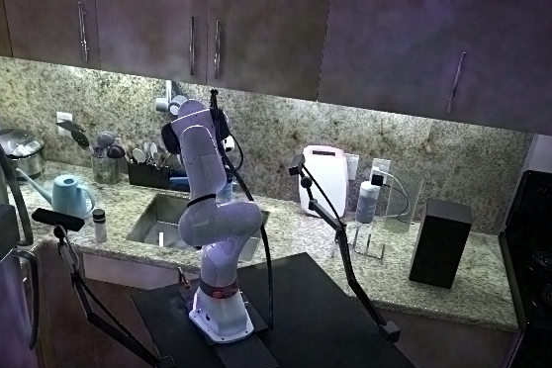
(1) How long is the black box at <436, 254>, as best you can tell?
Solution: 32 centimetres
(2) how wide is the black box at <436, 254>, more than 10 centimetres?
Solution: yes
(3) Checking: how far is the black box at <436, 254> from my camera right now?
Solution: 219 centimetres
